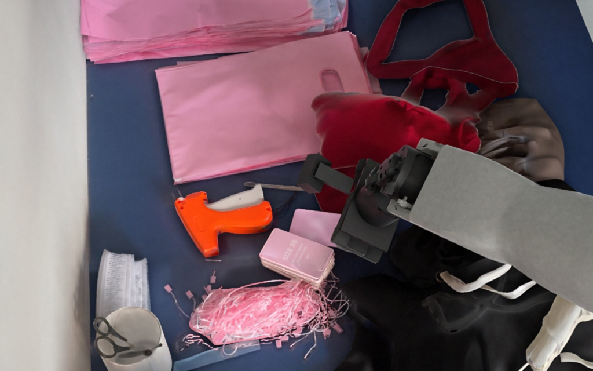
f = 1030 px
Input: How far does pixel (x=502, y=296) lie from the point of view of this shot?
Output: around 1.20 meters
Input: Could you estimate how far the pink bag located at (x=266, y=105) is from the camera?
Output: around 1.51 meters
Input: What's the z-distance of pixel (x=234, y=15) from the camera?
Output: around 1.60 meters
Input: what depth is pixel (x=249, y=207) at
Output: around 1.40 meters
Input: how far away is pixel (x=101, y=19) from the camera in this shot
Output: around 1.60 meters
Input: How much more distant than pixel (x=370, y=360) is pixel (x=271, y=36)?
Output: around 0.34 meters
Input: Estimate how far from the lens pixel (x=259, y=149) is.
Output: around 1.46 meters
